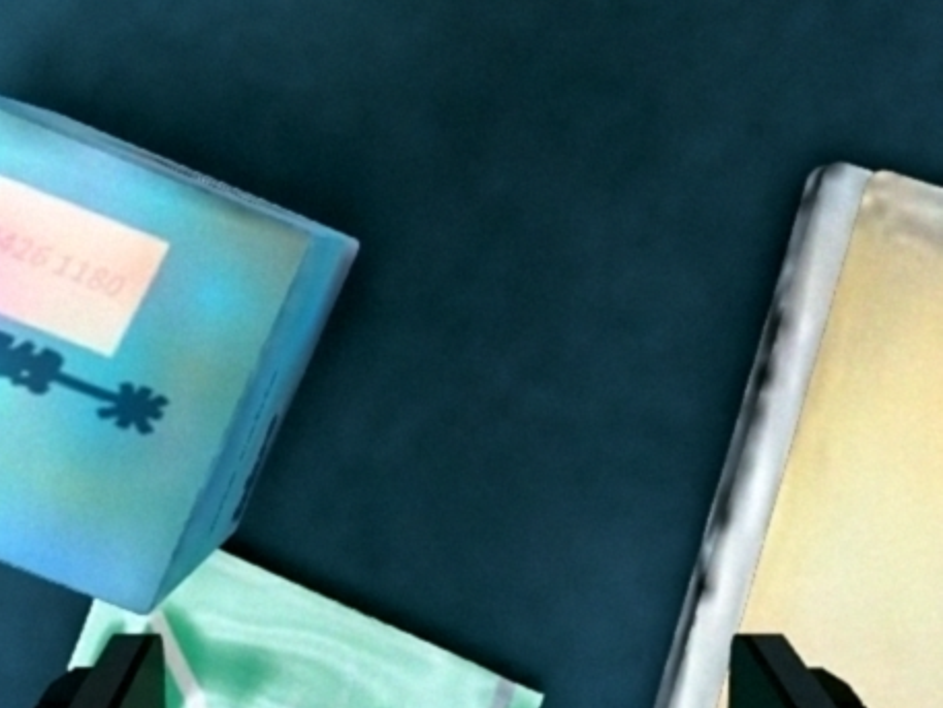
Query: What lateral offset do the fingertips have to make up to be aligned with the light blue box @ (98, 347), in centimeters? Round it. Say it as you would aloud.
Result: left: six centimetres
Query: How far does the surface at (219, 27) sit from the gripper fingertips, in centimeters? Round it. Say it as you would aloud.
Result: fifteen centimetres
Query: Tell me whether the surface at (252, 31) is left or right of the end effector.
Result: left
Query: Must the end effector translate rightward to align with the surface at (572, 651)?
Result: yes
